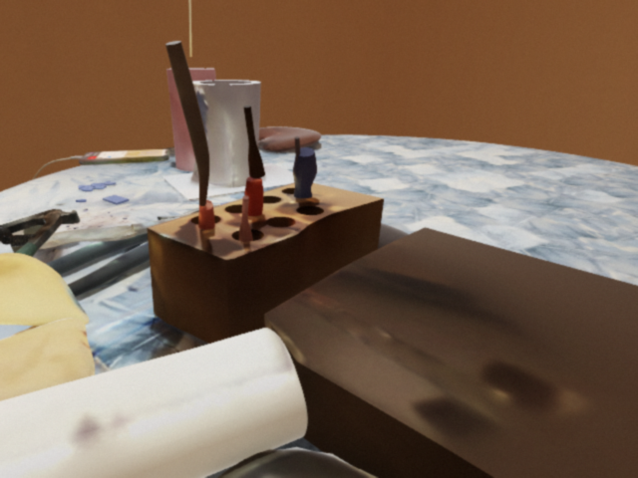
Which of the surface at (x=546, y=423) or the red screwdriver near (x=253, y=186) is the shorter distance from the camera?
The surface at (x=546, y=423).

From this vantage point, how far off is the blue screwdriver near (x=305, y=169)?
About 14.1 inches.

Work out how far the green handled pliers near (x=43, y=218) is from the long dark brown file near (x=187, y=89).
Estimated: 11.7 inches.

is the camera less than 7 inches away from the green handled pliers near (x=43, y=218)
no

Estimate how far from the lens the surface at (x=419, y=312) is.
Roughly 9.9 inches from the viewpoint.

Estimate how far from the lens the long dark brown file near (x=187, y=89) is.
That's 9.1 inches.

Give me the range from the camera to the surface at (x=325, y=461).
7.4 inches or so.

